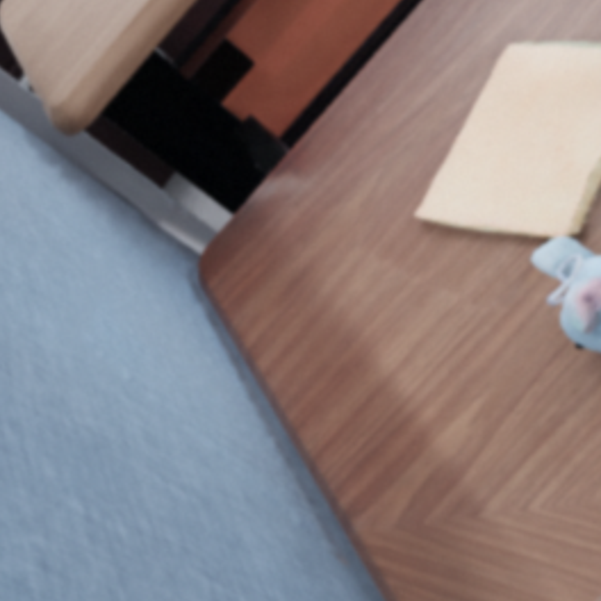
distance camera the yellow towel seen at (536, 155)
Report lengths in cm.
62.7
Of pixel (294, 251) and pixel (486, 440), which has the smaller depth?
pixel (486, 440)
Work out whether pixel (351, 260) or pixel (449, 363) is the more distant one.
pixel (351, 260)
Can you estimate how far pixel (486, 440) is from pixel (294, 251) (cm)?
20.9
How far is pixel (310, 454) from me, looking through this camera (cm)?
63.9
